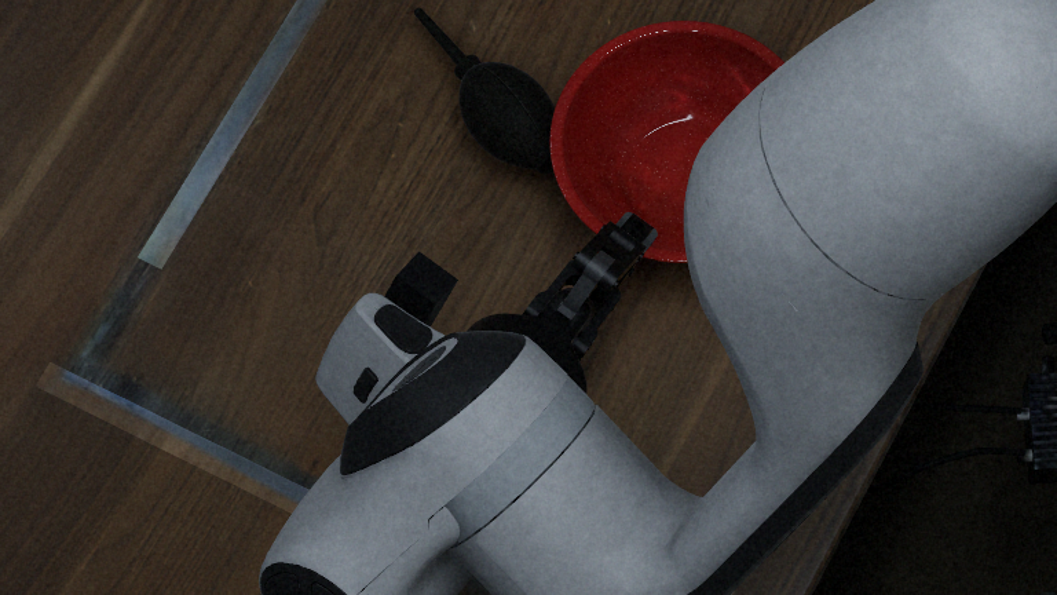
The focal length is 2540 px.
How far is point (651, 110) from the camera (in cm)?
161.4
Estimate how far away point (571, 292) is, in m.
1.326
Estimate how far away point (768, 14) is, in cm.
164.6
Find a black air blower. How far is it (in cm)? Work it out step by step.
Pixel: (507, 117)
Endpoints: (464, 122), (500, 62)
Size in the image = √((500 - 464)² + (122 - 62)²) = 70 px
Actual size ≈ 4.5 cm
Depth = focal length × actual size / size in the image = 2540 × 4.5 / 70 = 163.3 cm
